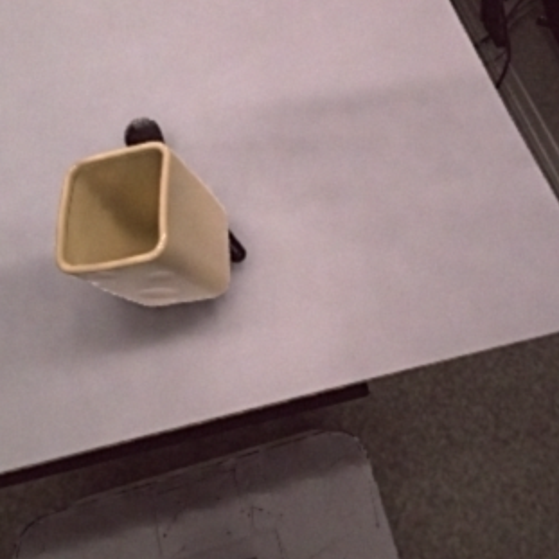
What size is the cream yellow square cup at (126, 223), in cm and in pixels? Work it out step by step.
True size ~ 12.0 cm
Endpoints: (57, 223), (227, 223)
Size in pixels = 227 - 57 = 170 px
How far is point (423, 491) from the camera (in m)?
0.888
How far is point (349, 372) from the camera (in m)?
0.363
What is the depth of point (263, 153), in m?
0.439
